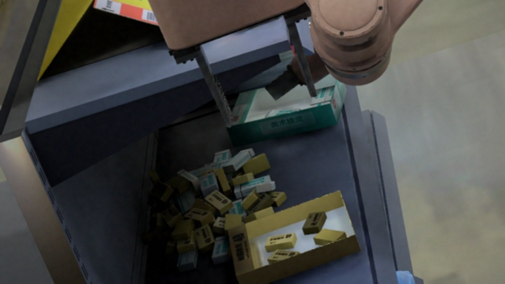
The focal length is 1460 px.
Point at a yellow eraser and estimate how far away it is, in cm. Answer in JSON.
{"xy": [254, 164], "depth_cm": 205.2}
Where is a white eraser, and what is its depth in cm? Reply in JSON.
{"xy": [242, 156], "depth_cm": 204.5}
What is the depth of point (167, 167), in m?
2.182
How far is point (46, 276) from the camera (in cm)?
199.0
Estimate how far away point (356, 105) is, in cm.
220.3
